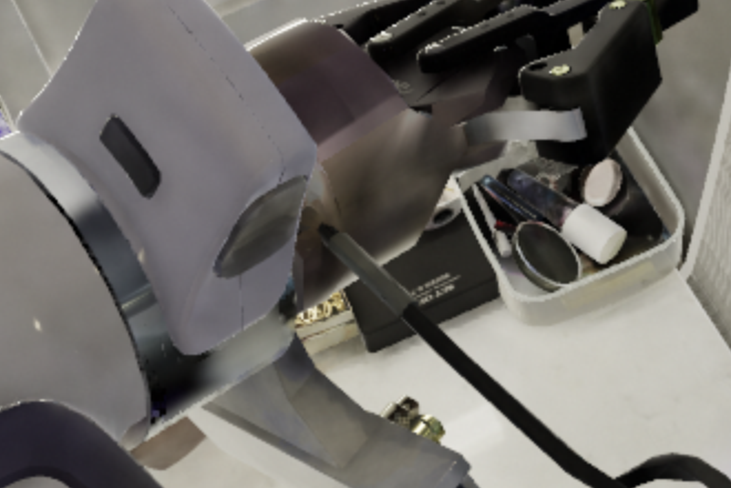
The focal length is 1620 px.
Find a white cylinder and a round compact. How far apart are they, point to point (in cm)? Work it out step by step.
White cylinder: at (585, 218), depth ≈ 124.3 cm
Round compact: at (546, 242), depth ≈ 124.1 cm
Gap in the image plane ≈ 3.6 cm
Depth gap = 124.3 - 124.1 = 0.2 cm
Straight-line distance = √(gap in the image plane² + depth gap²) = √(3.6² + 0.2²) = 3.6 cm
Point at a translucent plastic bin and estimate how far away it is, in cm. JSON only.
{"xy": [612, 278], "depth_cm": 122.8}
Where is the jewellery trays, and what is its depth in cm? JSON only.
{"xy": [335, 322], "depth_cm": 121.3}
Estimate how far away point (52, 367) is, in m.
0.376
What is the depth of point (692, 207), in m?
1.257
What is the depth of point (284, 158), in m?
0.366
